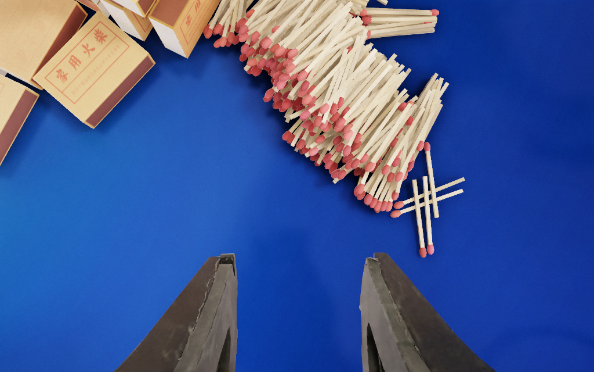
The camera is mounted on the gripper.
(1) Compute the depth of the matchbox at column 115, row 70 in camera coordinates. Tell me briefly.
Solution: 25.0 cm or so.
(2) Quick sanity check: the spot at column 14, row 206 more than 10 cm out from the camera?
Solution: Yes.
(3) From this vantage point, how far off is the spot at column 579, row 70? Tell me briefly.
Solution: It's 27.5 cm away.
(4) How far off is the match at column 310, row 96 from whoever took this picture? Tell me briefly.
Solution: That's 23.0 cm.
